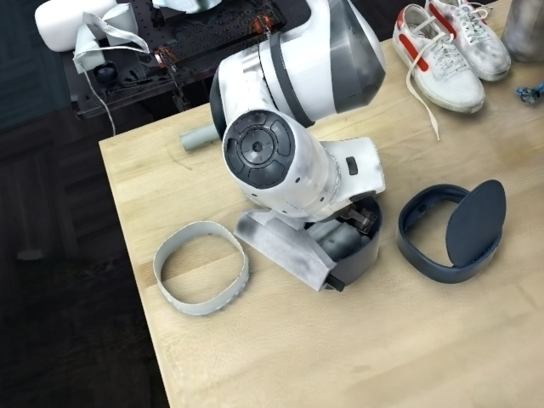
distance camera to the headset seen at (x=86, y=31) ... 1.13 metres
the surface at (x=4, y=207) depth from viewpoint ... 2.06 metres
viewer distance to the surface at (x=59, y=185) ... 2.09 metres
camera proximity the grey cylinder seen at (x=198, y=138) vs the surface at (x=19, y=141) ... the grey cylinder seen at (x=198, y=138)
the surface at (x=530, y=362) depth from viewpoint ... 0.74 metres
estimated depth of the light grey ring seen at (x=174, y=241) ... 0.87 metres
